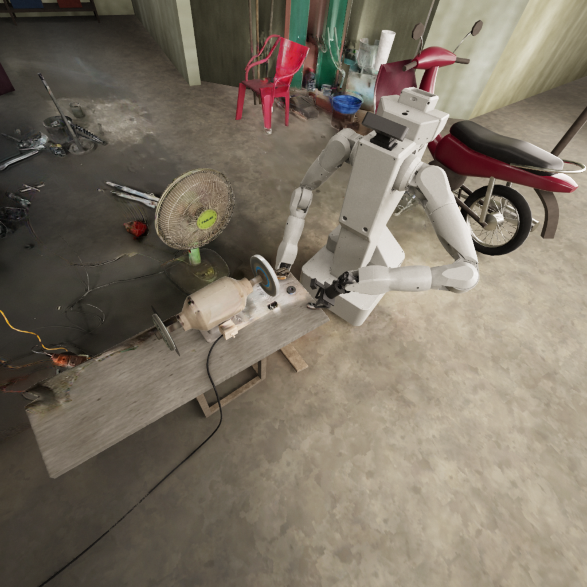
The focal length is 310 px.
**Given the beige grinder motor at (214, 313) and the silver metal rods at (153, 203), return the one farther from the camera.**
the silver metal rods

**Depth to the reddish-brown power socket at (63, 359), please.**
around 5.0 ft

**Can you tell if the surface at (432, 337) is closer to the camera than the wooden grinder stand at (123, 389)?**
no

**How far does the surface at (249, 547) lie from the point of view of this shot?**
around 4.3 ft

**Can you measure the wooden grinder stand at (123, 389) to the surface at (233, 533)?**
around 2.6 ft

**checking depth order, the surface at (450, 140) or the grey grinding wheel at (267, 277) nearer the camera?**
the grey grinding wheel at (267, 277)

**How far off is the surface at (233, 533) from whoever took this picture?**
around 4.4 ft

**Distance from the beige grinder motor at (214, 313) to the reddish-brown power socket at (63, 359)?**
around 3.0 ft

